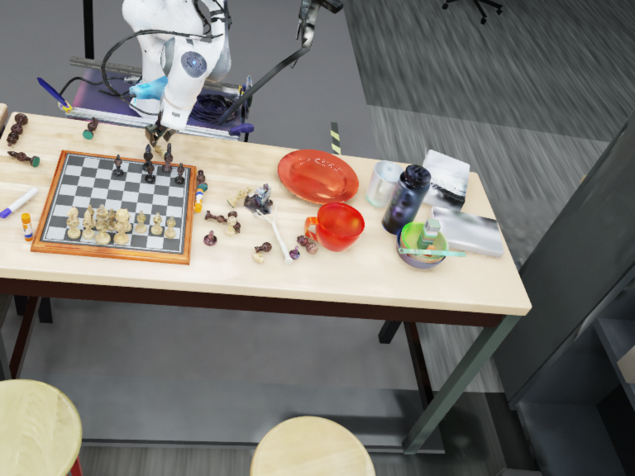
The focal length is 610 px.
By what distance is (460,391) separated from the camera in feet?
6.837

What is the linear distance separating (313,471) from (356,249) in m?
0.605

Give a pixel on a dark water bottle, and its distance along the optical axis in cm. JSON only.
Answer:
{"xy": [393, 216], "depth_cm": 176.9}

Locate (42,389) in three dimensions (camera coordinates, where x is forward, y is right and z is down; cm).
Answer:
(156.2, -70.6, 38.9)

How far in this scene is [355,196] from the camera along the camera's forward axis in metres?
1.898

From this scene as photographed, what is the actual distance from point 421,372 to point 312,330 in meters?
0.589

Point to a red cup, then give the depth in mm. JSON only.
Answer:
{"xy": [343, 218], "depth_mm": 1764}

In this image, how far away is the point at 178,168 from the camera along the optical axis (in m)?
1.689

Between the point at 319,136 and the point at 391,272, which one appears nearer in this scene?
the point at 391,272

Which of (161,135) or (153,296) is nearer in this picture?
(153,296)

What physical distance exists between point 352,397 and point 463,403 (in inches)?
19.78

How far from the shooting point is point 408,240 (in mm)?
1778

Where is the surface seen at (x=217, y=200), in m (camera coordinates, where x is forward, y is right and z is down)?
(1.741, -0.285, -0.108)

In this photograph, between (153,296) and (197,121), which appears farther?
(197,121)

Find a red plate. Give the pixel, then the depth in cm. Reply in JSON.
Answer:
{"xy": [306, 182], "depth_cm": 188.2}

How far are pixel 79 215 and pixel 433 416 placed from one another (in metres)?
1.403

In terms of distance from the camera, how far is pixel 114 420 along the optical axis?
2.244 meters

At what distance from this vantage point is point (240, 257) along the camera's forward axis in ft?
5.286

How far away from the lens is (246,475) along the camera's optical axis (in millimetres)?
2219

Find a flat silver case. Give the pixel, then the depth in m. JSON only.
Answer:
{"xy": [482, 235], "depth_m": 1.860}

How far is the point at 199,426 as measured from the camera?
2305 mm
